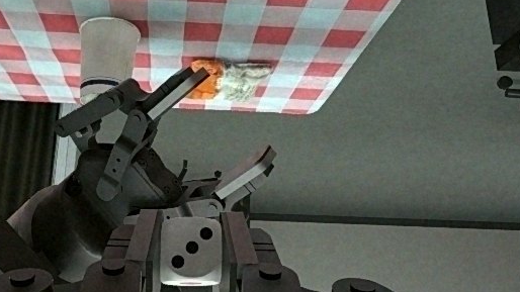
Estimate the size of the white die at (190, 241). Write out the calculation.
True size ≈ 2.0 cm
Endpoints: (190, 217), (190, 285)
Size in pixels = 285 - 217 = 68 px
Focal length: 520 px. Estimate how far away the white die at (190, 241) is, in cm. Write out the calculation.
Distance from the camera = focal length · true size / size in pixels = 520 · 2.0 / 68 = 15.3 cm
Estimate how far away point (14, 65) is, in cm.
70.1
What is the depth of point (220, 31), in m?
0.60
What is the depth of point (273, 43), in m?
0.62
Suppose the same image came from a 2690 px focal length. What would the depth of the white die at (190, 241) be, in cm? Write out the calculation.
Distance from the camera = focal length · true size / size in pixels = 2690 · 2.0 / 68 = 79.1 cm
